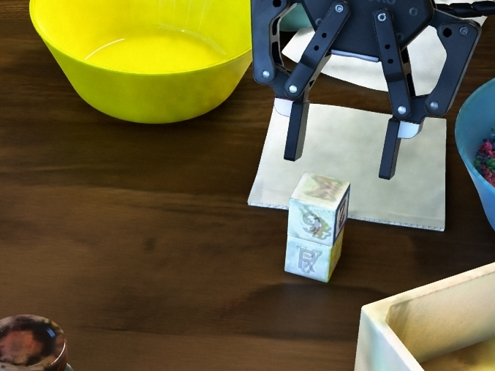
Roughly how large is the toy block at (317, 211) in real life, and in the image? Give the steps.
True size ≈ 4.1 cm
Edge pixels: (310, 241), (326, 176)
Apparent size = √((326 - 310)² + (241 - 176)²) = 67 px
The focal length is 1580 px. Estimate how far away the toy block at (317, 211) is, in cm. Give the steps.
Depth = focal length × true size / apparent size = 1580 × 4.1 / 67 = 96.7 cm
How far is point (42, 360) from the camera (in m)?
0.786
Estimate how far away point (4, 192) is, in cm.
105.9
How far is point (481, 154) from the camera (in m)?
1.031
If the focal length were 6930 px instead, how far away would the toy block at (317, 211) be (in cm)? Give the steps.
Depth = focal length × true size / apparent size = 6930 × 4.1 / 67 = 424.1 cm
